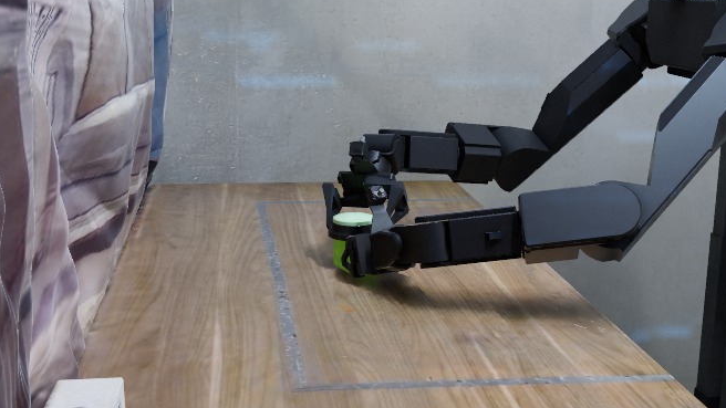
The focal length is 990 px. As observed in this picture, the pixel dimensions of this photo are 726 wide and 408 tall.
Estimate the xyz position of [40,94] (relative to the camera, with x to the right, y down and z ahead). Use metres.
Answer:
(-0.295, -0.100, 0.903)

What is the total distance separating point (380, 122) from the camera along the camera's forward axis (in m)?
2.412

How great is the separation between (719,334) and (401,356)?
0.812m

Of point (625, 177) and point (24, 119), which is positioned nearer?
point (24, 119)

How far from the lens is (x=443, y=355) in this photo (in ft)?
4.238

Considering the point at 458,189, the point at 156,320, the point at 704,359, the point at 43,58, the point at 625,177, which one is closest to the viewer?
the point at 43,58

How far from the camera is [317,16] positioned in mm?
2345

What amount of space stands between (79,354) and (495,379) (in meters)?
0.507

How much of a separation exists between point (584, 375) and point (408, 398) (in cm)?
23.5

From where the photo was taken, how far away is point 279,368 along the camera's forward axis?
1.238m

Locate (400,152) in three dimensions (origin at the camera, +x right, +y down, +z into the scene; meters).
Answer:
(0.067, -0.093, 1.780)

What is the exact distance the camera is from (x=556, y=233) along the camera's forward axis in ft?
4.547

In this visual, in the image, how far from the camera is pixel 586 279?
2.548 metres

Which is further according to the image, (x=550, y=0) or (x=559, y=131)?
(x=550, y=0)

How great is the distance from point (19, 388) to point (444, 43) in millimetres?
1737

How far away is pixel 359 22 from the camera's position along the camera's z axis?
235.8 cm

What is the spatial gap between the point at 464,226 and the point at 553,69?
109.9 centimetres

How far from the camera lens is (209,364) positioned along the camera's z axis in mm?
1249

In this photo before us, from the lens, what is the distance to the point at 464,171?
186.8cm

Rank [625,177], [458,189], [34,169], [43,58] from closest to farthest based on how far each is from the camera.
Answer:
[34,169] → [43,58] → [458,189] → [625,177]

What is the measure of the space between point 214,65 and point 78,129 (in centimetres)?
108.1

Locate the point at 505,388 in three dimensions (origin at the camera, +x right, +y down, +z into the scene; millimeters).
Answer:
(170, 221, 1188)

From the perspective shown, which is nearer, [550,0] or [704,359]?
[704,359]
